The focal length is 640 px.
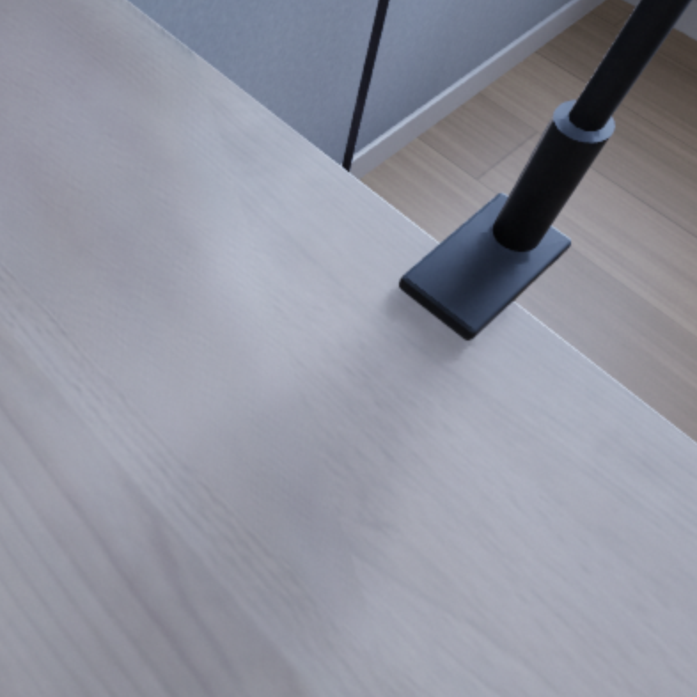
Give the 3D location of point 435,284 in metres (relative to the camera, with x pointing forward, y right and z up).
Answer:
(0.258, 0.030, 0.022)

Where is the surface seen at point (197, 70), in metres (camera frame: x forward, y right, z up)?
(0.311, -0.074, 0.130)

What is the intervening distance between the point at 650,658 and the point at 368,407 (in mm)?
115

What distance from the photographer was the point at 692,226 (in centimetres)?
136.5

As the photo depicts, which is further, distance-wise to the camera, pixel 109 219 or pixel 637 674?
pixel 109 219

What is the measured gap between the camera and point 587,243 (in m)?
1.31

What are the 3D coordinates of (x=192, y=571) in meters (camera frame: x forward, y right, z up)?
(0.194, -0.050, -0.072)

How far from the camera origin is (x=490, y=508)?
0.22 metres

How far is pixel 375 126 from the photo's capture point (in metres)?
1.24

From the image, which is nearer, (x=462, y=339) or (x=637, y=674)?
(x=637, y=674)

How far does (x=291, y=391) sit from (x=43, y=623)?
0.11 metres

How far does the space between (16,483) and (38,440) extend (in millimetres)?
17

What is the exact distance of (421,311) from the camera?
26.0 cm

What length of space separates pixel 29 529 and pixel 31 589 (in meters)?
0.02

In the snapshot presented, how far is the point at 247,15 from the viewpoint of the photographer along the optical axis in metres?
0.79

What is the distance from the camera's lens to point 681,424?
1.14 meters

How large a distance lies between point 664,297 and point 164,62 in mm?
1142

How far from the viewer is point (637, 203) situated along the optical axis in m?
1.38

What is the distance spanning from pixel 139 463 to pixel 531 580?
0.438ft

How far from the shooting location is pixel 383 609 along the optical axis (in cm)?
20.0
